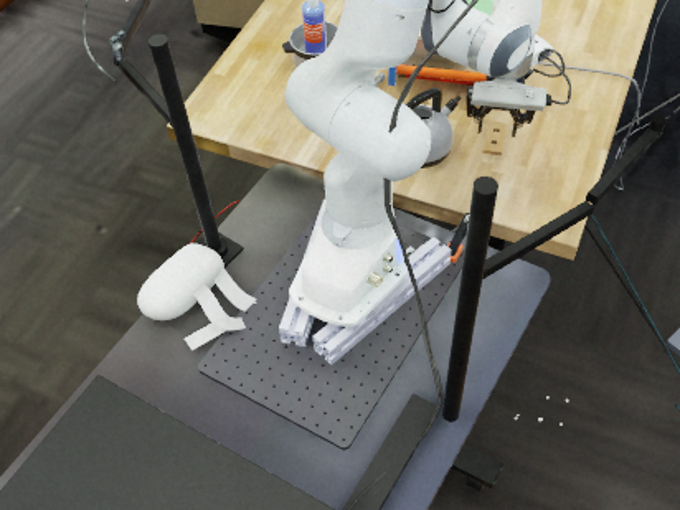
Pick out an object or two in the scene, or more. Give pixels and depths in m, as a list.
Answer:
- blue bottle [319, 43]: 1.917 m
- headset [179, 279]: 1.494 m

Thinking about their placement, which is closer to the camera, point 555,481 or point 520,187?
point 520,187

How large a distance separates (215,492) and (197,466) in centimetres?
5.2

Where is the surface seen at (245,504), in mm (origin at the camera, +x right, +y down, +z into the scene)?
(-139, 364, 1227)

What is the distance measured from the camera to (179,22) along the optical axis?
3308mm

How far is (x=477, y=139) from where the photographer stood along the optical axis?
5.879ft

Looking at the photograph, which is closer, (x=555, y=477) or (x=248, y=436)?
(x=248, y=436)

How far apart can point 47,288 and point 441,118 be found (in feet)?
4.632

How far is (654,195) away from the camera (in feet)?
8.802

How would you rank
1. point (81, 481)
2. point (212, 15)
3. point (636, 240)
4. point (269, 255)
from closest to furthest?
point (81, 481) < point (269, 255) < point (636, 240) < point (212, 15)

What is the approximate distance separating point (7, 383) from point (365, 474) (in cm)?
140.3

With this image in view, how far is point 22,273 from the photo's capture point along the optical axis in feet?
8.415

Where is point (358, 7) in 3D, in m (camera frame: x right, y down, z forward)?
(0.025, -0.328, 1.110)

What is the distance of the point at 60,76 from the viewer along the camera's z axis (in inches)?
123.13

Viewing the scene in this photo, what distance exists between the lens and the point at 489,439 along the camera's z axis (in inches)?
86.19

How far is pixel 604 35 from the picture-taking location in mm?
1990

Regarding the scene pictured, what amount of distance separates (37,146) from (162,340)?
1670 millimetres

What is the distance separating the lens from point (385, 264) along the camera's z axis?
1.446 m
